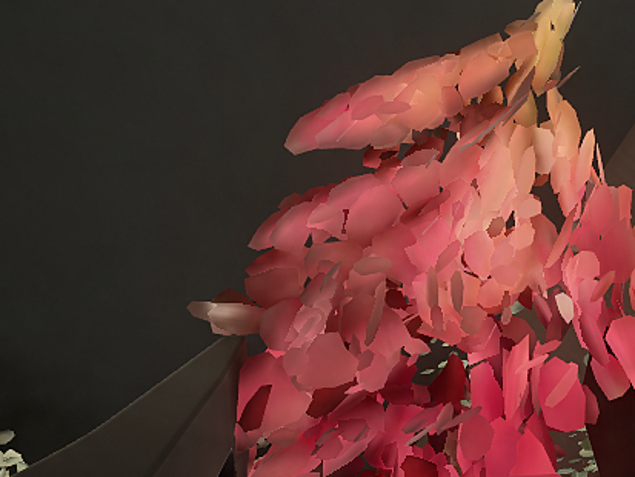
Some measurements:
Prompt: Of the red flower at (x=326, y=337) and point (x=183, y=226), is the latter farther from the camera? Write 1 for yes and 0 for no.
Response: 1

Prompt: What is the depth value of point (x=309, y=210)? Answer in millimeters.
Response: 82 mm.

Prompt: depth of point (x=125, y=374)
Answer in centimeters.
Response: 21.2 cm.

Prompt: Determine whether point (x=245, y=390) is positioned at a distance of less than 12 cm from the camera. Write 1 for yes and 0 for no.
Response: 1

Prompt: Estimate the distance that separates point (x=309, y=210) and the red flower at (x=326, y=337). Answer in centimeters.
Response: 2.5 cm.

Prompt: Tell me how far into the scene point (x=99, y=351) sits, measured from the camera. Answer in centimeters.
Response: 20.8 cm.

